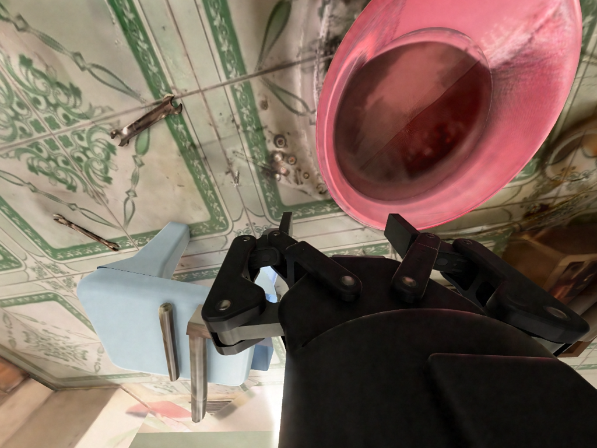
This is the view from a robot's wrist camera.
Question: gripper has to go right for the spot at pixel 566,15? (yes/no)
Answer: yes

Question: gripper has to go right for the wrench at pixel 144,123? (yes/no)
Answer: no

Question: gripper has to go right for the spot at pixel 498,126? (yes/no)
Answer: yes

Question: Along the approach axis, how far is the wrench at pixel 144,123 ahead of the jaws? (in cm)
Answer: 17.1 cm

